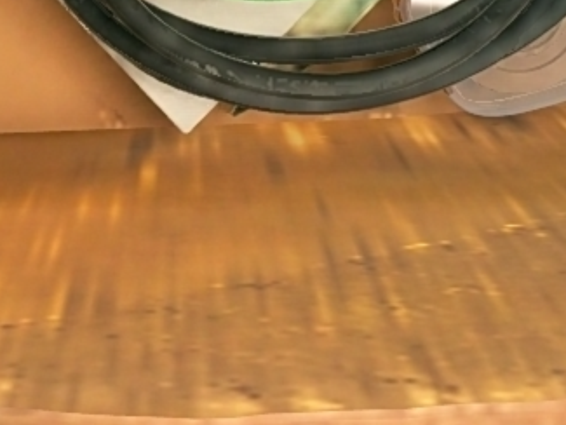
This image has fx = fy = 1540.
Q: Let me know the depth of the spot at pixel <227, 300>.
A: ~0.199 m.
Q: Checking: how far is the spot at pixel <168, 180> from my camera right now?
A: ~0.261 m.
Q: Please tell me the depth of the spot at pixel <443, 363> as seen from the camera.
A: ~0.178 m.
